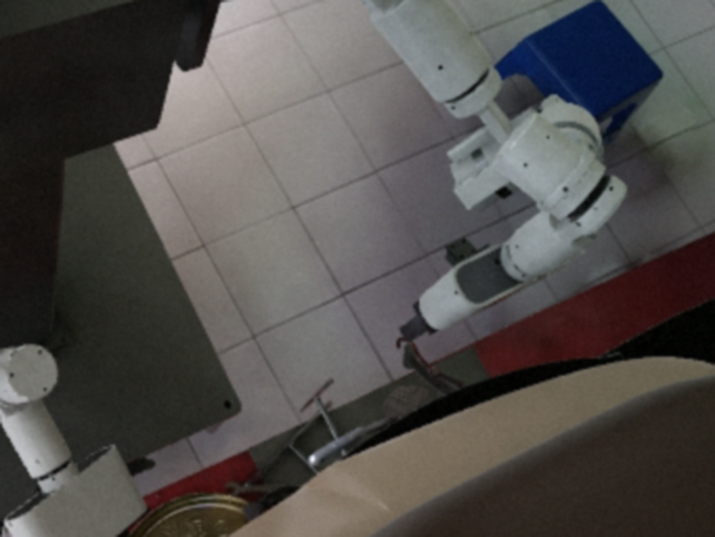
From the camera's viewpoint, the closer of the spot at pixel <143, 357> and the blue plastic stool @ <554, 57> is the spot at pixel <143, 357>.
Looking through the camera, the spot at pixel <481, 143> is about 4.0 ft away.
The spot at pixel <533, 231> is at a depth of 3.3 ft.
